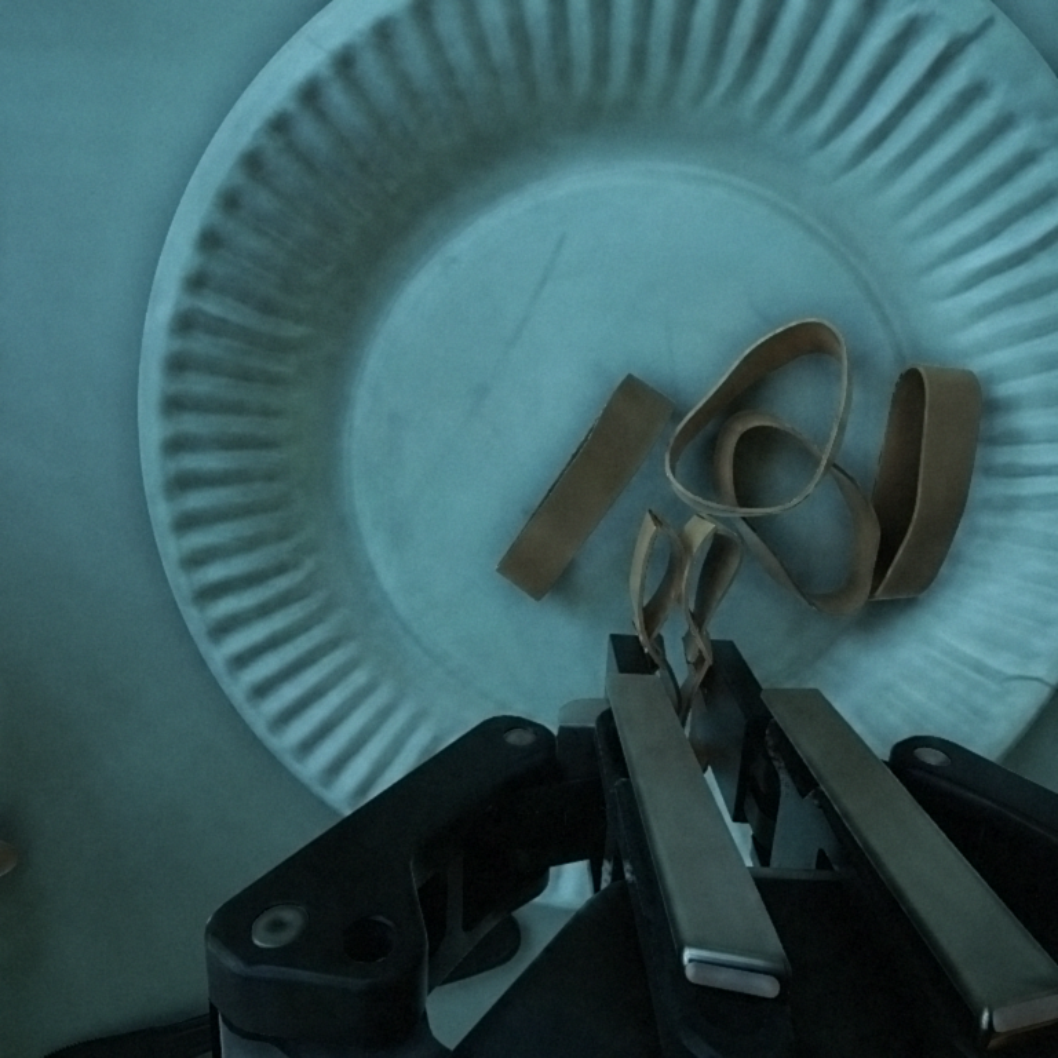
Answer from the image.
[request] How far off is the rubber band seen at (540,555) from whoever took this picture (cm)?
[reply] roughly 17.2 cm
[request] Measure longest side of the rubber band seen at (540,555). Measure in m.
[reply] roughly 0.055 m
